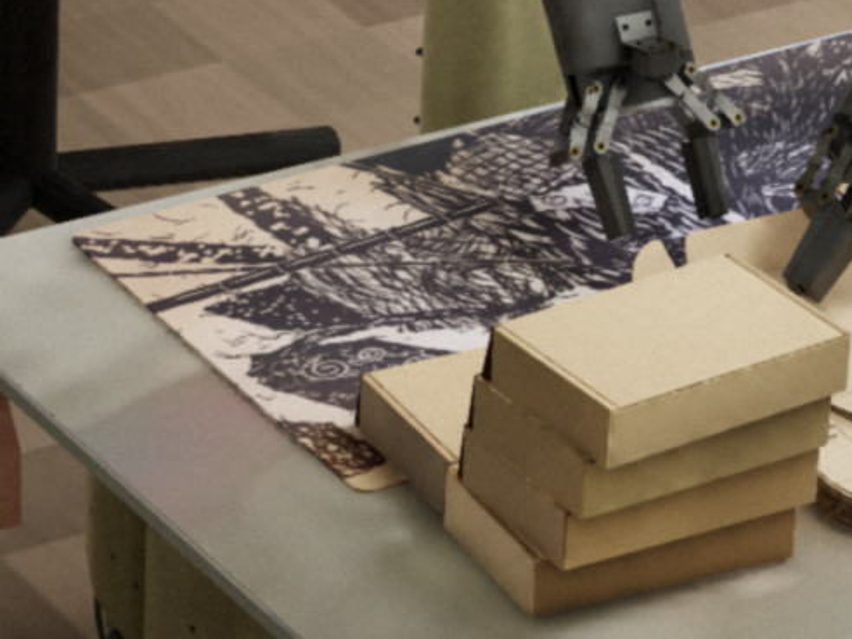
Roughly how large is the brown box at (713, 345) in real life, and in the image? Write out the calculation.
Physical size ≈ 20.0 cm
Opposite edges: (519, 406), (822, 312)
Size in pixels = √((822 − 519)² + (406 − 312)²) = 317 px
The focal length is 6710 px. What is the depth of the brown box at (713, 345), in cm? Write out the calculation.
Distance = focal length × physical size ÷ size in pixels = 6710 × 20.0 ÷ 317 = 423.3 cm
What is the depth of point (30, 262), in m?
4.50
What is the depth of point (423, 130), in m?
4.96
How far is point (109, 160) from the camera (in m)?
5.95
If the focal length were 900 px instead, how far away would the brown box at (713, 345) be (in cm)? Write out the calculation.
Distance = focal length × physical size ÷ size in pixels = 900 × 20.0 ÷ 317 = 56.8 cm
